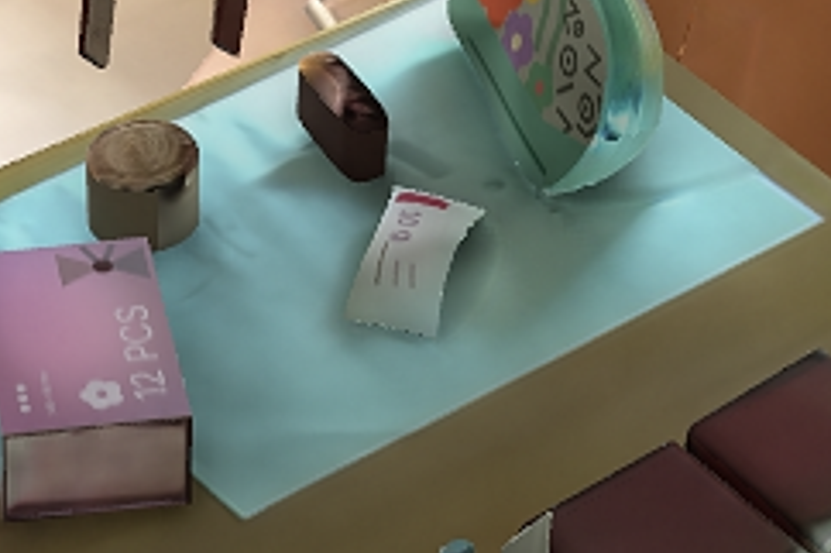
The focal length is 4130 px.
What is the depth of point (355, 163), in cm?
237.0
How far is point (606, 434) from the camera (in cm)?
219.8
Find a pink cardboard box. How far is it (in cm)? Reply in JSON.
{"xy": [90, 376], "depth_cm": 215.5}
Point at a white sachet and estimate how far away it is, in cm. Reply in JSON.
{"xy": [413, 300], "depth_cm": 226.2}
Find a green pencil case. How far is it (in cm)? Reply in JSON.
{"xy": [595, 104], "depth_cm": 230.4}
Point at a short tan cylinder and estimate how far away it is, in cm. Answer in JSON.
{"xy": [128, 194], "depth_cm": 230.7}
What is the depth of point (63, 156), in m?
2.407
